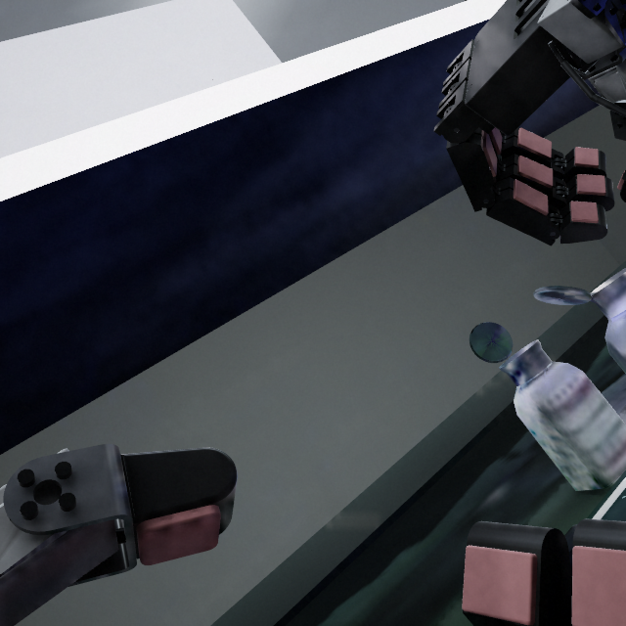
[request] What is the Euclidean distance between point 106,574 and the bottle at 574,421 in cm? Round it.
[reply] 45 cm
[request] Camera distance of the bottle at 574,421 in cm? Round it.
[reply] 56 cm
[request] Could you estimate how far point 516,455 is from the camera in cm? Round it.
[reply] 86 cm
